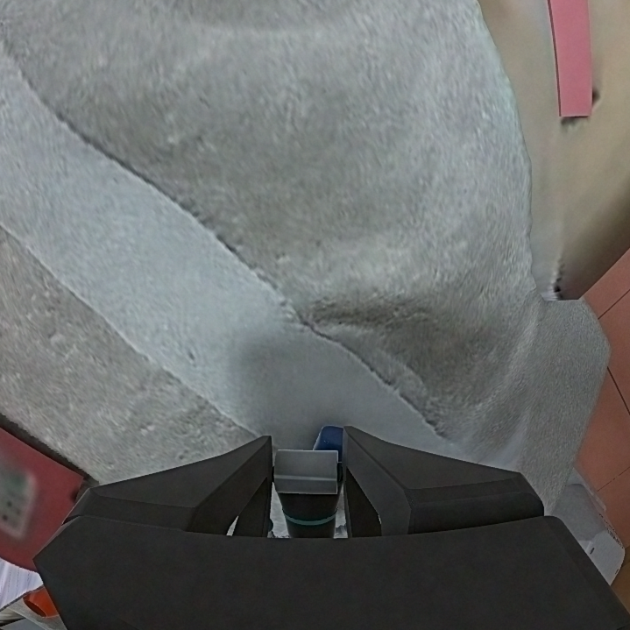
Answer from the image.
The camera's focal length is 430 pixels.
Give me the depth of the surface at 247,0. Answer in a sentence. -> The surface at 247,0 has a depth from the camera of 3.2 inches.
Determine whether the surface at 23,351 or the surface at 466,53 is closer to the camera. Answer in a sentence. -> Comparing the surface at 23,351 with the surface at 466,53, the nearer to the camera is the surface at 466,53.
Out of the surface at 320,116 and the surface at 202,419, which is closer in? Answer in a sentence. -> Of the surface at 320,116 and the surface at 202,419, the camera is closer to the surface at 320,116.
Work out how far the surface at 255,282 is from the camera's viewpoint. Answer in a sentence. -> Looking through the camera, the surface at 255,282 is about 5.3 inches away.
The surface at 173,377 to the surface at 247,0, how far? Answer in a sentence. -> The actual distance between the surface at 173,377 and the surface at 247,0 is close to 4.7 inches.
